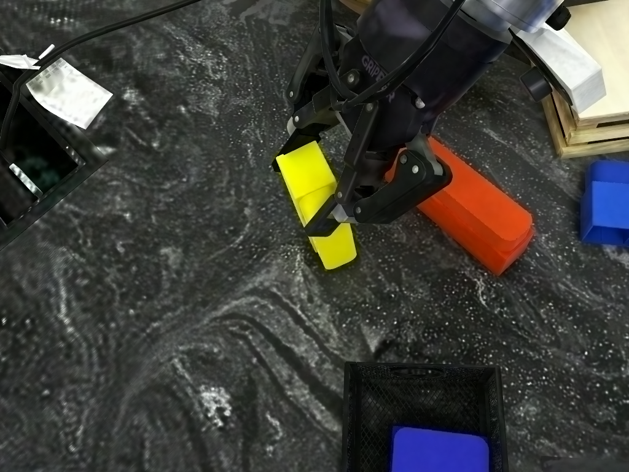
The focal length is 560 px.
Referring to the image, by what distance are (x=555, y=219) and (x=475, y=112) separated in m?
0.122

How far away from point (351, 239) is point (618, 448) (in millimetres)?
233

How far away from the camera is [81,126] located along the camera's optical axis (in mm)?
564

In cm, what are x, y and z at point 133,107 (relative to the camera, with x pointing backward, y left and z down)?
(-56.6, 18.4, -13.0)

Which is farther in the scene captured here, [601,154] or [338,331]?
[601,154]

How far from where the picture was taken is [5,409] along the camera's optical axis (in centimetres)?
45.5

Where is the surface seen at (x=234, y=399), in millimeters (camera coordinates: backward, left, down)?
(-431, 62, 127)

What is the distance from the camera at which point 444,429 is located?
400 millimetres

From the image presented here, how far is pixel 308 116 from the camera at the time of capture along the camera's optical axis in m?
0.372

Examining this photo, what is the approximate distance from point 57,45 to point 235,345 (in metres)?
0.411

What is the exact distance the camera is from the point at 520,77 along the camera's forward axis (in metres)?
0.345

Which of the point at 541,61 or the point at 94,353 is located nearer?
the point at 541,61

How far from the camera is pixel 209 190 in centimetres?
51.2

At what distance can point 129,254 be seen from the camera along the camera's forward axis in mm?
497

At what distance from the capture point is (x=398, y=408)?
1.341 ft

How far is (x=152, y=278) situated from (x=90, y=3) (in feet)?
1.185

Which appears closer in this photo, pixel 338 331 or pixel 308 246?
pixel 338 331
